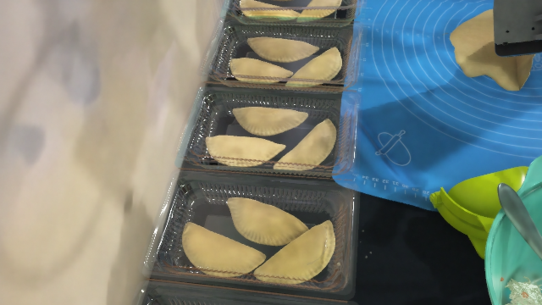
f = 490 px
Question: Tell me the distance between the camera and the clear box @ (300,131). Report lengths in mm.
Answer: 527 millimeters

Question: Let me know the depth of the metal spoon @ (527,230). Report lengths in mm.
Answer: 361 millimeters

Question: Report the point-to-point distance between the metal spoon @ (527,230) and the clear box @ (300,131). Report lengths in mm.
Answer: 241 millimeters

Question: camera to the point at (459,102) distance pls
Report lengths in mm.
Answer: 557 millimeters

